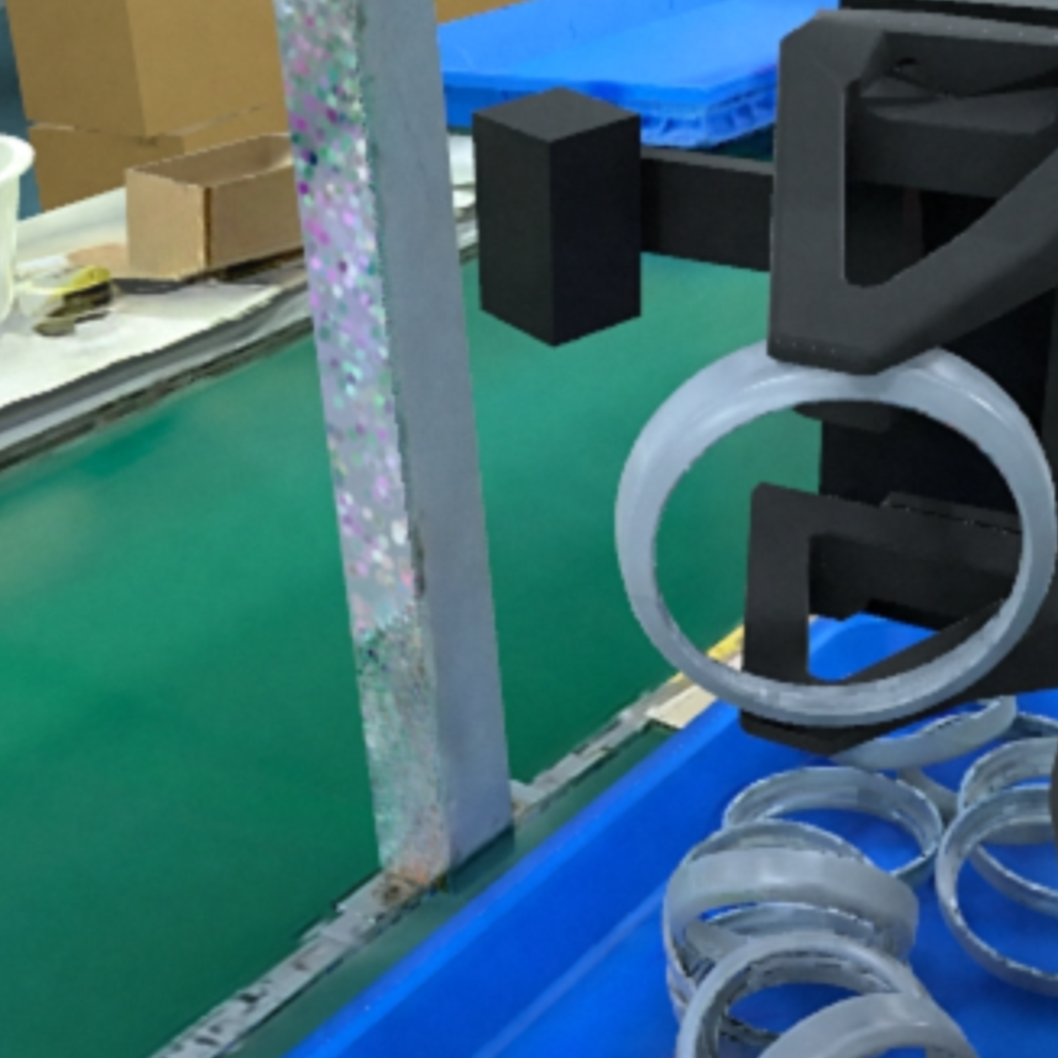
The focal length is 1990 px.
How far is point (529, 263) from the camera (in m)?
0.385
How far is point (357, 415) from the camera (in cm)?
53.0
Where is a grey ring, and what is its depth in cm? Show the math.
Location: (700, 409)
Opposite edges: (615, 526), (1057, 542)
Size in the image = sqrt((1057 - 615)^2 + (542 - 526)^2) = 442 px
Actual size: about 5.9 cm
Depth = focal length * actual size / size in the image = 1990 * 5.9 / 442 = 26.6 cm
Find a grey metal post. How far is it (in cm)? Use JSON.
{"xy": [428, 687], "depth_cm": 54.8}
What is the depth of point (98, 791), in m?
0.662
